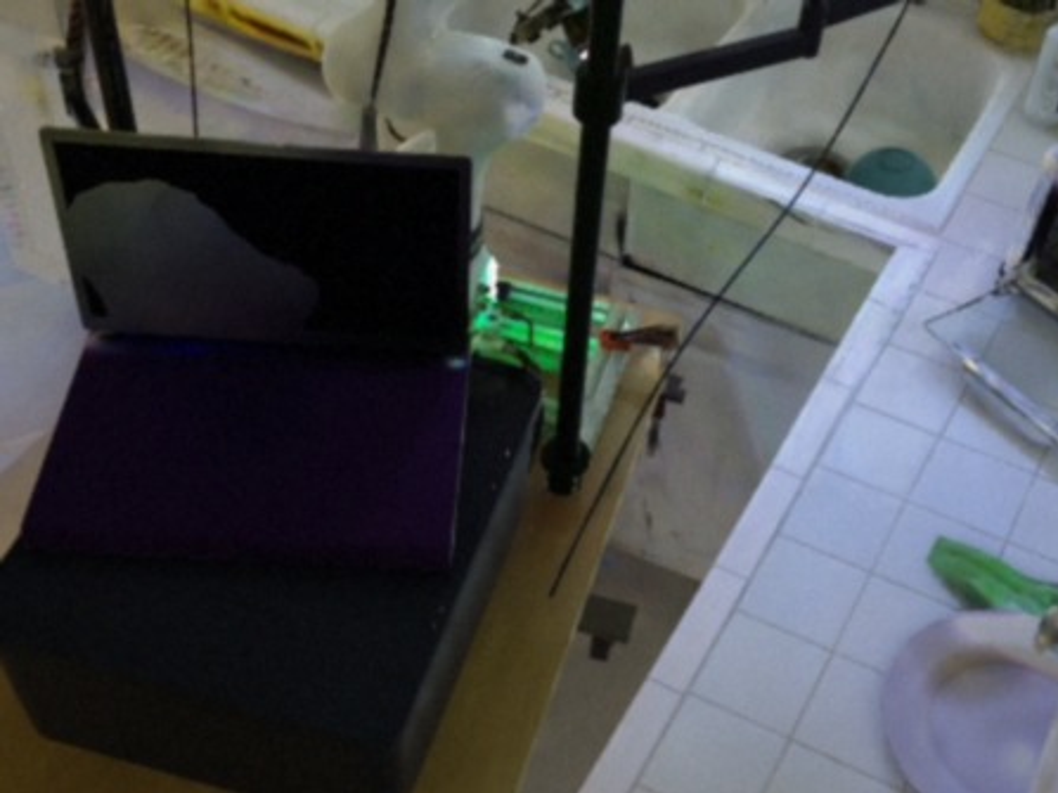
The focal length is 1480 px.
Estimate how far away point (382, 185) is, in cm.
140.0
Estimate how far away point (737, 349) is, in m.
2.12
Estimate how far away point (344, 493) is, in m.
1.42
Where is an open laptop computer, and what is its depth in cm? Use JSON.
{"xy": [275, 263], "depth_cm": 146.9}
